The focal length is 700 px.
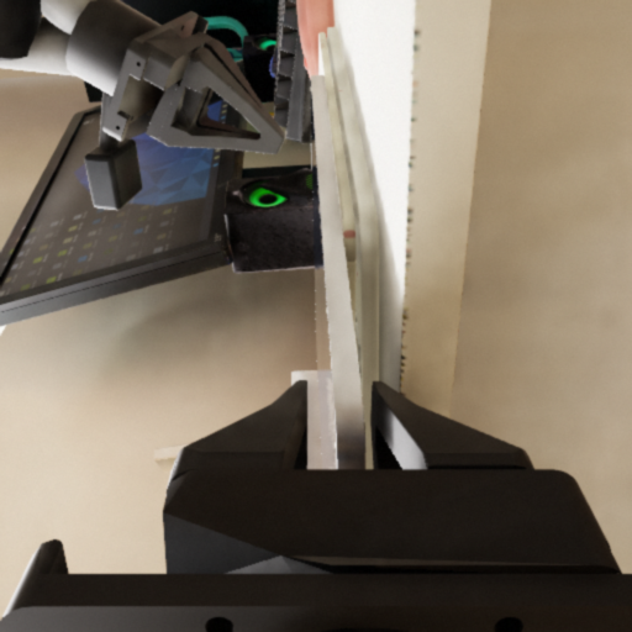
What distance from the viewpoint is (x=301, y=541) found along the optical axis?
11.0 centimetres

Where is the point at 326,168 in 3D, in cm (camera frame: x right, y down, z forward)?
(0.4, -5.6, 26.7)

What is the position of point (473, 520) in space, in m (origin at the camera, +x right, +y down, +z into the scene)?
(0.025, 0.032, 0.110)

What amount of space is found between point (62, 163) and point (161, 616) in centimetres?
89.3

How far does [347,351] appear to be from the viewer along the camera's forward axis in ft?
0.600

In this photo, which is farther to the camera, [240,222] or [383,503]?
[240,222]

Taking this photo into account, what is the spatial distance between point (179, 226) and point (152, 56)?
0.282 meters

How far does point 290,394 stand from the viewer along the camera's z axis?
17.5 centimetres

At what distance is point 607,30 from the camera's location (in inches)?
6.76

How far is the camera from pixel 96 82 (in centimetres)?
45.9

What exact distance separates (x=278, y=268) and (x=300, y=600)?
580 mm

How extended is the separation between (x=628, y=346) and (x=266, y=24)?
1105 mm

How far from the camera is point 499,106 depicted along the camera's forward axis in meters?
0.183

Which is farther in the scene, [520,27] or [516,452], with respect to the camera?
[520,27]

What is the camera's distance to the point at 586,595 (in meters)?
0.097

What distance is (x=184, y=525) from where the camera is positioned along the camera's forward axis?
111mm

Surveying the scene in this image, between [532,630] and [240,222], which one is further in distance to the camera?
[240,222]
